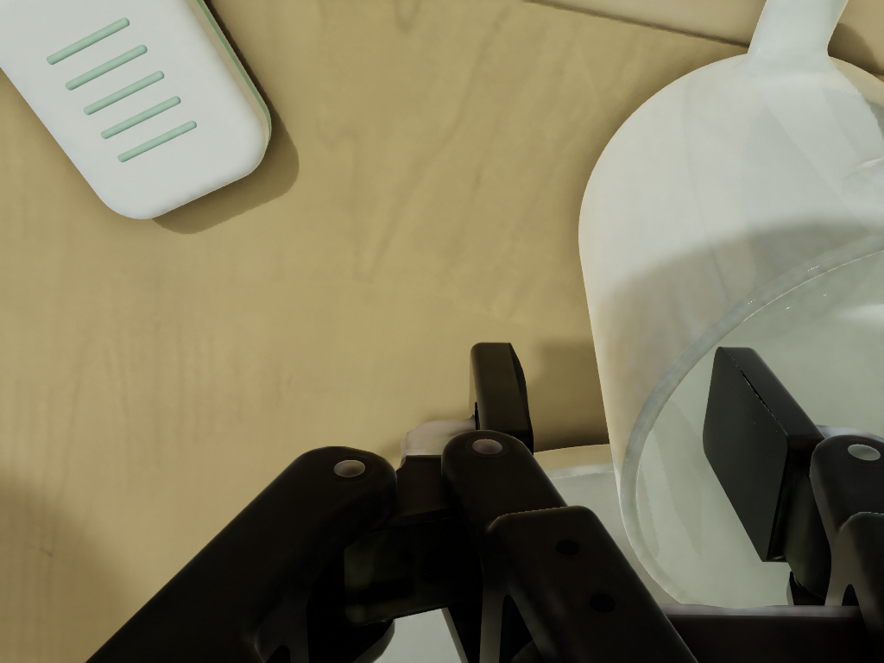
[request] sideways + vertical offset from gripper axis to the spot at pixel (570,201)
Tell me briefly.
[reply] Move 0.2 centimetres to the right and 1.7 centimetres up.
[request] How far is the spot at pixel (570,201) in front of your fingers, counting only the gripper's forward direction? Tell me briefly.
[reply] That'd be 7.2 centimetres.
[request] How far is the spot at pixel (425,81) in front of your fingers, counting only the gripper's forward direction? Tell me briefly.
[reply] That'd be 6.4 centimetres.
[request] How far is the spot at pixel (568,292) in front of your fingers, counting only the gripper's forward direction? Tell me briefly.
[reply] That'd be 7.8 centimetres.
